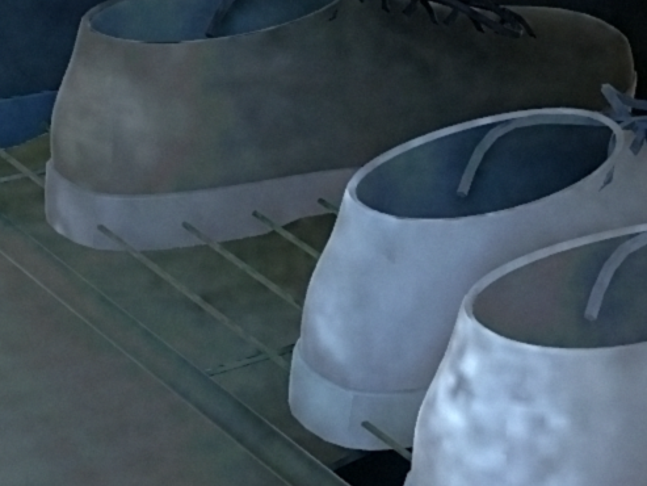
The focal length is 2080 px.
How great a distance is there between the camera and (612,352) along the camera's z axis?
1.798 feet

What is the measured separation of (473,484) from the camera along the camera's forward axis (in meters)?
0.553

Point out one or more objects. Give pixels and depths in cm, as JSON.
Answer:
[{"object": "shoe rack", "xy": [183, 382], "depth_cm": 64.9}]

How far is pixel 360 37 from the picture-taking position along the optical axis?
0.762 meters

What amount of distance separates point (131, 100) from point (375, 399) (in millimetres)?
161

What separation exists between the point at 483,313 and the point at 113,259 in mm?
435

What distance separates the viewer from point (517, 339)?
1.973 feet

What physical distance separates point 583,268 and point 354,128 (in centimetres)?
18.1

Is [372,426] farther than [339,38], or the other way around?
[339,38]

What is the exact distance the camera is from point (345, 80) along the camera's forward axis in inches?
29.88

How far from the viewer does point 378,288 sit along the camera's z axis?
622 millimetres

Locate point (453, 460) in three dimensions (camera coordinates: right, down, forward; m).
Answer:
(0.035, 0.058, 0.556)

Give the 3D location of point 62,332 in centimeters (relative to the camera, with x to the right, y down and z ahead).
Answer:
(-11.5, 4.0, 92.0)

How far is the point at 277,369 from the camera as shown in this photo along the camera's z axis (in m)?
0.908

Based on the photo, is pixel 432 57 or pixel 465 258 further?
pixel 432 57

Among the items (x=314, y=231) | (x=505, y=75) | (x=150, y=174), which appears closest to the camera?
(x=150, y=174)

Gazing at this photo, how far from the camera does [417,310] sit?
0.625 m
